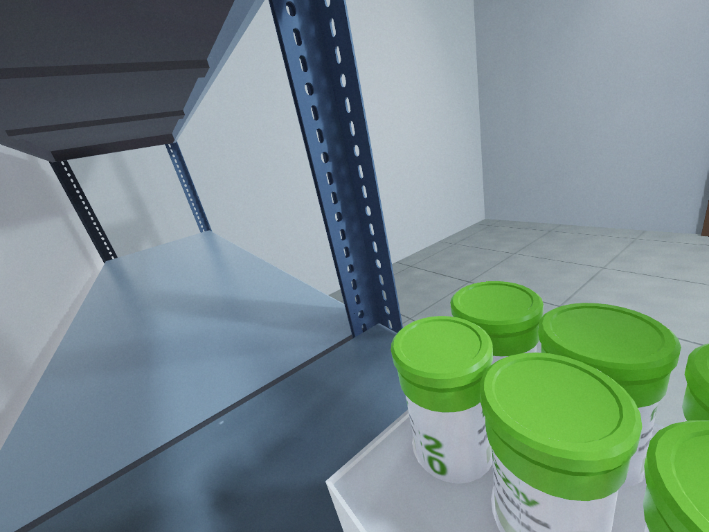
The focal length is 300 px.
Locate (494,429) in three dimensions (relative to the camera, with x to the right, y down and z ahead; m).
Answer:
(0.034, 0.039, 0.073)

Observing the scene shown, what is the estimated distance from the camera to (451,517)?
0.313ft

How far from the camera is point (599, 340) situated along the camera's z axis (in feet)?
0.286

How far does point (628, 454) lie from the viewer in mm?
60

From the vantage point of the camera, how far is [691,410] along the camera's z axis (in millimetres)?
74

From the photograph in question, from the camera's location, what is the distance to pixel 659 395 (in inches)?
3.20

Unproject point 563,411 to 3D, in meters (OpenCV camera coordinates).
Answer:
(0.048, 0.033, 0.070)

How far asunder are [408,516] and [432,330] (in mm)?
60

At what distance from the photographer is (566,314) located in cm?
10.1

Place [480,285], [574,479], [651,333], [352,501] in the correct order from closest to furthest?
[574,479], [651,333], [352,501], [480,285]

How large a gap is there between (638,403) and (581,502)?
0.033 m

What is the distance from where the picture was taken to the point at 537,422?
0.068 m

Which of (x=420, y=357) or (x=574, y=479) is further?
(x=420, y=357)

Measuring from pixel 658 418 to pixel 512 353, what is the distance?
145.7 cm

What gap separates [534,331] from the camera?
108mm

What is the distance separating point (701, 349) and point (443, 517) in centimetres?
8.6

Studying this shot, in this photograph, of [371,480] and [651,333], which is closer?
[651,333]

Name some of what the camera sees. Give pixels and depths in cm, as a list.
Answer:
- green-capped tablet tube (574, 416): 6.8 cm
